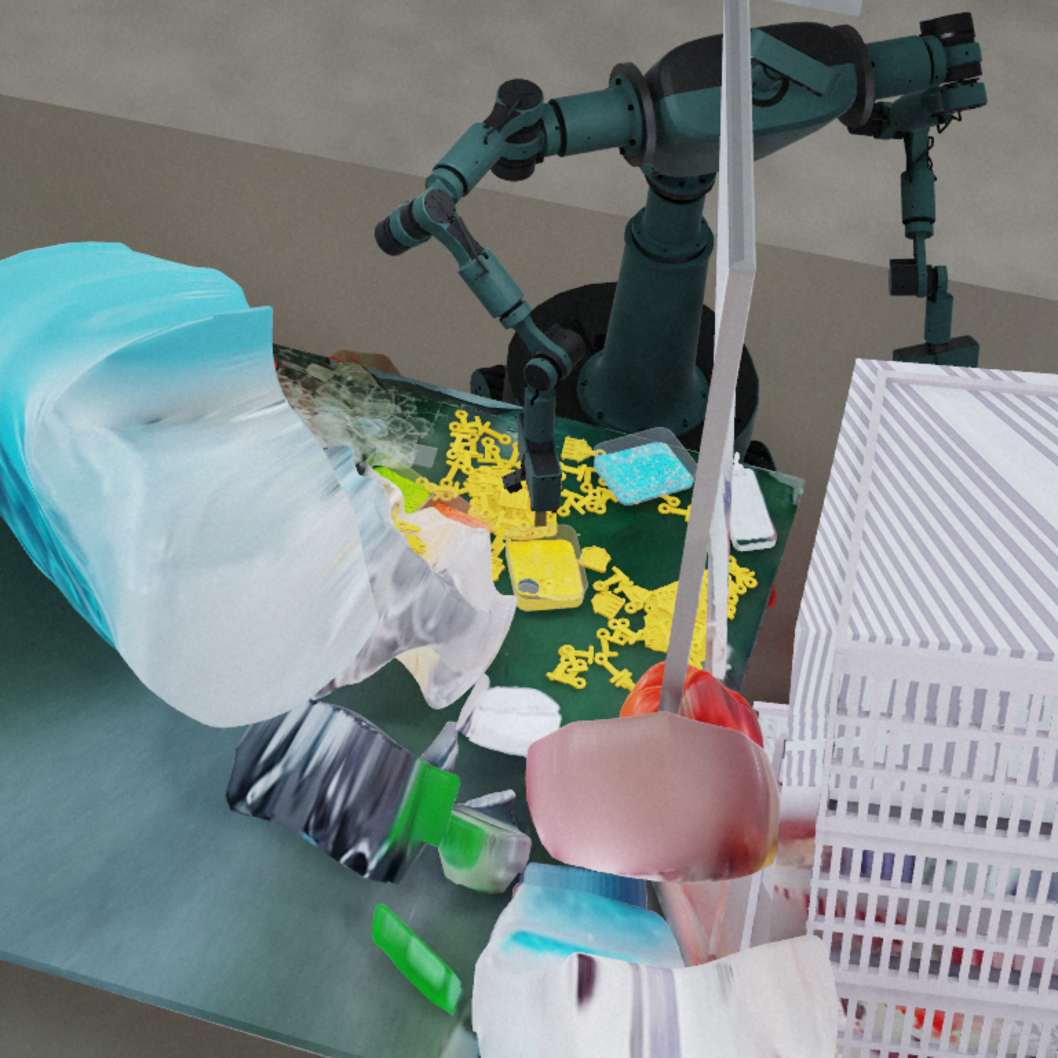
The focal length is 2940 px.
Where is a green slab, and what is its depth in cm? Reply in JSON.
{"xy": [422, 958], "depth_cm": 409.6}
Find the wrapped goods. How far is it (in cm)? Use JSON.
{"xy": [252, 582], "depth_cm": 410.3}
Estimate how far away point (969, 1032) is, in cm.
416.7
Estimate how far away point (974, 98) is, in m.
4.83
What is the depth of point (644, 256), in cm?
516.6
